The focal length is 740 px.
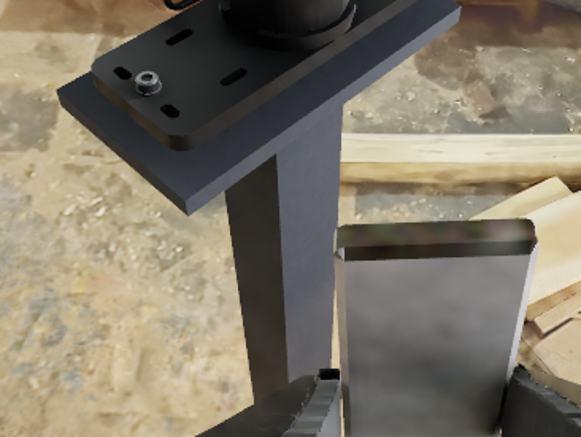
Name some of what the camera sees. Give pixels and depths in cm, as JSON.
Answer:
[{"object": "long grey metal bar", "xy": [413, 425], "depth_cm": 9.5}]

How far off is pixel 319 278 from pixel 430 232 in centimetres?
51.1

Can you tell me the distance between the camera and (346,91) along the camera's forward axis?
1.292 ft

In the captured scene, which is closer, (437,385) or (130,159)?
(437,385)

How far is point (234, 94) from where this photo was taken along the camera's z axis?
1.128 ft

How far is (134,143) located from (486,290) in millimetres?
312

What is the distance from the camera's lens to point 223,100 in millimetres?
341

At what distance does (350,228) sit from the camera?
7.6cm

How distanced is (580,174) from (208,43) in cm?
132.5

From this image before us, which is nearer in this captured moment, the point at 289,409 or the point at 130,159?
the point at 289,409

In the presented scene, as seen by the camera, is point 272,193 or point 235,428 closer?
point 235,428

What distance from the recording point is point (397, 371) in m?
0.09

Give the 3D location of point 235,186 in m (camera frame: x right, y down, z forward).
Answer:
(-0.036, -0.021, 0.498)

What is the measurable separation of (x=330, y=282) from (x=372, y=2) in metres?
0.28

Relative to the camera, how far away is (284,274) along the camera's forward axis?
531mm

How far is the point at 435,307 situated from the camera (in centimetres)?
7.8

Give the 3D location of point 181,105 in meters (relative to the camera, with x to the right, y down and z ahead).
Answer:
(-0.049, -0.051, 0.340)

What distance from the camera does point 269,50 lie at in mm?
362
